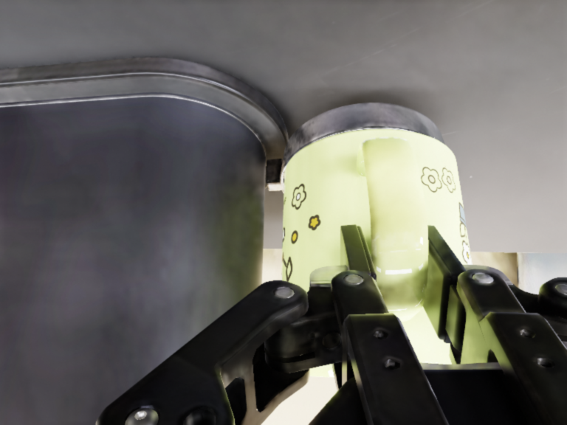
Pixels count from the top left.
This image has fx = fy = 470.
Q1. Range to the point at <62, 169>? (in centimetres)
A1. 21.4

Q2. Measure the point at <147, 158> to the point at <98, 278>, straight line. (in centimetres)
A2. 5.8

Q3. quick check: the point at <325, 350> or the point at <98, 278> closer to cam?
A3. point at <325, 350>

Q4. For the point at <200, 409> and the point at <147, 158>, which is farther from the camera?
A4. point at <147, 158>

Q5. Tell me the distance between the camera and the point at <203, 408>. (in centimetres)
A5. 8.4

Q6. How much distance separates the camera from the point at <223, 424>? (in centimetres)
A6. 8.0

